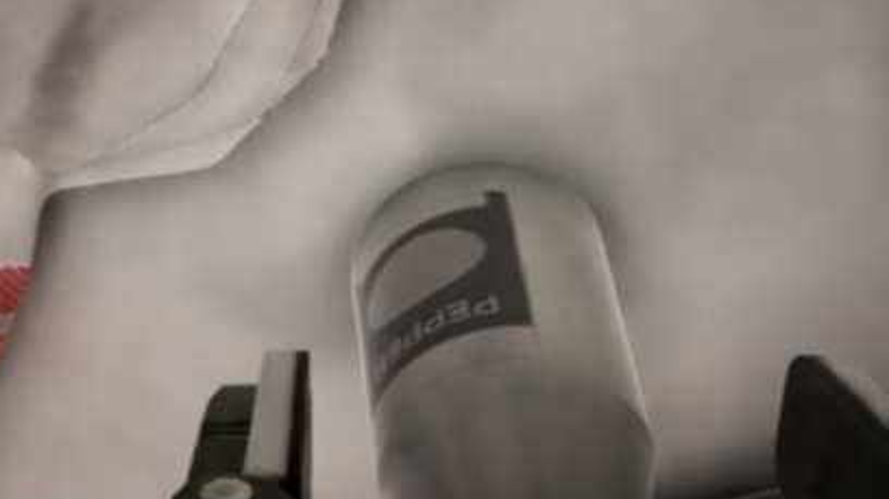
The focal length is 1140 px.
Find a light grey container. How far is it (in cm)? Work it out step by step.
Pixel: (504, 264)
Opposite edges: (364, 381), (629, 346)
Span in the image = √((629 - 364)² + (381 - 346)²) = 267 px
Physical span ≈ 3.9 cm
Distance from the camera = focal length × physical span / span in the image = 1140 × 3.9 / 267 = 16.7 cm
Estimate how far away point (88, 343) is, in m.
0.211
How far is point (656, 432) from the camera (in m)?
0.225
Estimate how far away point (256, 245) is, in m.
0.199
